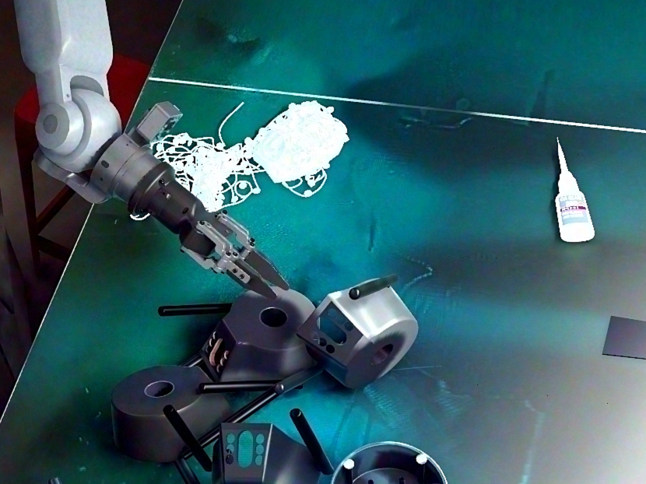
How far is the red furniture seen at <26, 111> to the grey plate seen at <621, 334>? 3.9 feet
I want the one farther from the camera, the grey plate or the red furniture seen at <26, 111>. The red furniture
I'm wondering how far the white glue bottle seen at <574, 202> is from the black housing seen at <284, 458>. 1.8 feet
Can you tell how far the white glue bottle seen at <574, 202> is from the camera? 5.2 feet
